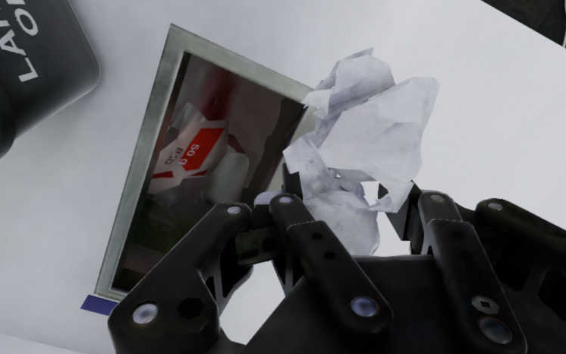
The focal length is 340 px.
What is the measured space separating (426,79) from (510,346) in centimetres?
10.3

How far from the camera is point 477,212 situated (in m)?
0.122

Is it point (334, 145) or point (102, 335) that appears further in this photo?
point (102, 335)

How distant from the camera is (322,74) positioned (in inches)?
13.20

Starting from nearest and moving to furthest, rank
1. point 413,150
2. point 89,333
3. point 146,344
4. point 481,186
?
point 146,344, point 413,150, point 481,186, point 89,333

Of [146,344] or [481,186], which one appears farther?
[481,186]

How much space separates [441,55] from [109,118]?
0.334 meters

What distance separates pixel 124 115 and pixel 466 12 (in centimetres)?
34.2

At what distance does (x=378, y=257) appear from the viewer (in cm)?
9.8

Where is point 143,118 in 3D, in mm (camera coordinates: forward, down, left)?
(349, -59, 142)

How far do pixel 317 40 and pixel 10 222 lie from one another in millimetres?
397

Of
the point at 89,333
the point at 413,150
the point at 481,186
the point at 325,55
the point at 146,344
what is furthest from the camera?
the point at 89,333

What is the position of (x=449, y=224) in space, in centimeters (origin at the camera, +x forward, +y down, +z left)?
(10.1, 1.4, -4.9)

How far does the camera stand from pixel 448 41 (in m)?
0.326

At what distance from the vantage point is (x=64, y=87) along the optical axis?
256 millimetres

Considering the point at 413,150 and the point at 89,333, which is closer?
the point at 413,150

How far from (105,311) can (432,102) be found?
0.482 meters

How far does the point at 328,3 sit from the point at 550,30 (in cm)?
121.5

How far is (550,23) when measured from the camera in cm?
111.5

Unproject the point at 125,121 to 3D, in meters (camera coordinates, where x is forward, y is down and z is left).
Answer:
(0.350, -0.056, 0.160)

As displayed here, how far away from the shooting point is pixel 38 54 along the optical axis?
0.758 feet

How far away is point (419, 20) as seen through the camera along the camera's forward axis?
12.49 inches

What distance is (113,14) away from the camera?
307 millimetres
